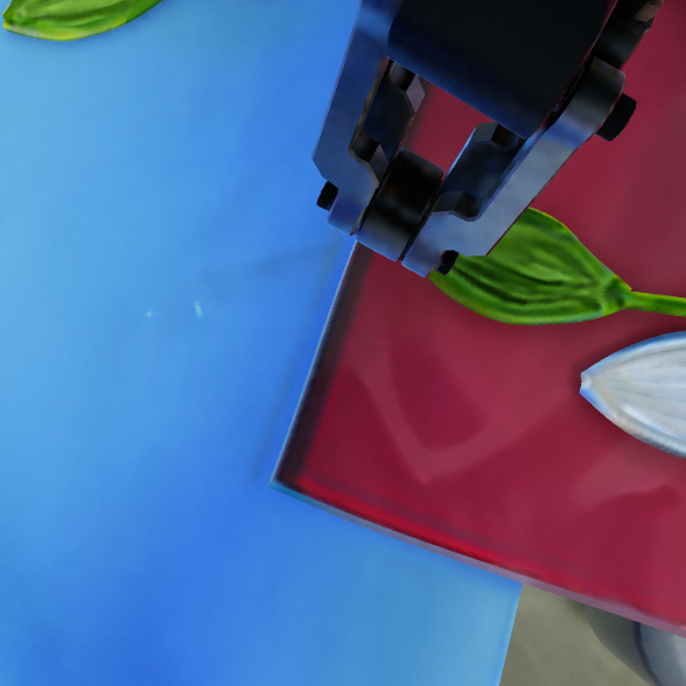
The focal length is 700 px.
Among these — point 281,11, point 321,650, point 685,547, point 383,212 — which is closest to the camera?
point 383,212

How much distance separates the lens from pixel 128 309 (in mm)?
284

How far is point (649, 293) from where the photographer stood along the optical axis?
23.8cm

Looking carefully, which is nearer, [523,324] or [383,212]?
[383,212]

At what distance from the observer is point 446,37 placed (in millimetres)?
95

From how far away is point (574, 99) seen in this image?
9.8 cm

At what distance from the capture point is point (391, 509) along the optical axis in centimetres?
24.0

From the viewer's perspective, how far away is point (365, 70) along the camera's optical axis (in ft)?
0.361

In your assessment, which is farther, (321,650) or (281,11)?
(281,11)

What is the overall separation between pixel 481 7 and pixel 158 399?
0.689ft

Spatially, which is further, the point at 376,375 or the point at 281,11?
the point at 281,11

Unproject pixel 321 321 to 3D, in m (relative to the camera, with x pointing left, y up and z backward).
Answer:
(0.008, 0.007, -0.269)

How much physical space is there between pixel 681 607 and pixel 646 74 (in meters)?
0.185

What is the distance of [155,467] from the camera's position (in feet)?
0.867

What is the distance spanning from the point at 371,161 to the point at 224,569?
0.576 ft

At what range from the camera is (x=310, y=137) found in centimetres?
29.0

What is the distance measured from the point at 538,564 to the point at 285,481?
0.092 m

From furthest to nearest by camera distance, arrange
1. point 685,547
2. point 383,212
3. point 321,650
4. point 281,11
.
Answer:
1. point 281,11
2. point 321,650
3. point 685,547
4. point 383,212

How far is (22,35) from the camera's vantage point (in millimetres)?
325

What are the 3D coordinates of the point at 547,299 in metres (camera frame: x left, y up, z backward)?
(-0.070, 0.014, -0.242)

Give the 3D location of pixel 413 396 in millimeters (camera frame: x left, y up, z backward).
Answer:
(-25, -20, -249)

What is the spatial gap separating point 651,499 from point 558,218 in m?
0.103

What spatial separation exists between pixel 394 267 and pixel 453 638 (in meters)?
0.134
